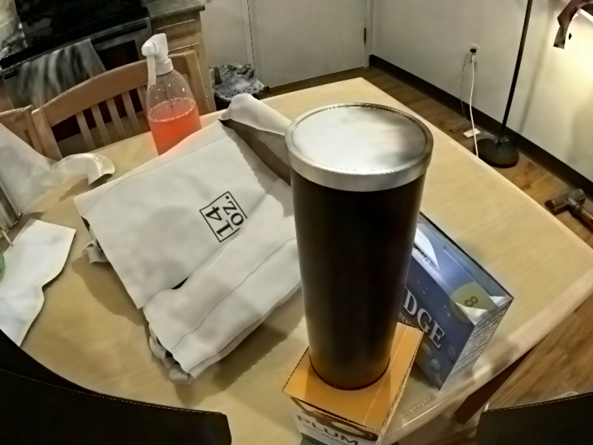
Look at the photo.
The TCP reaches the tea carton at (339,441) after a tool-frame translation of 7 mm to the left, 145 mm down and 137 mm forward.
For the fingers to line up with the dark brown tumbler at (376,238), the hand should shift 9 mm to the right.
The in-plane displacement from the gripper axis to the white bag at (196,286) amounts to 168 mm to the left and 77 mm down.
